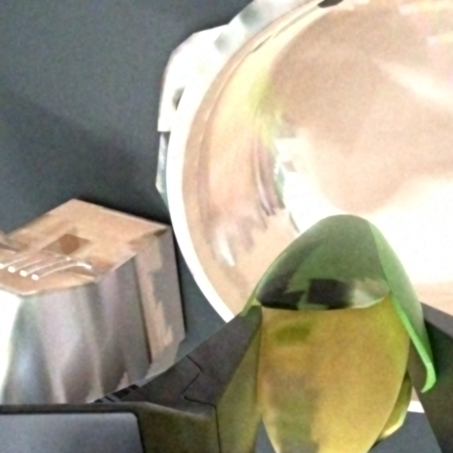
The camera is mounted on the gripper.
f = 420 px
Tell me the sideways offset of the fork relative to the end effector.
Options: 4.6 inches right | 4.6 inches left
4.6 inches left
Would moving the gripper 4 inches in its pointing direction leave it still before the fork?
Options: Yes | No
No
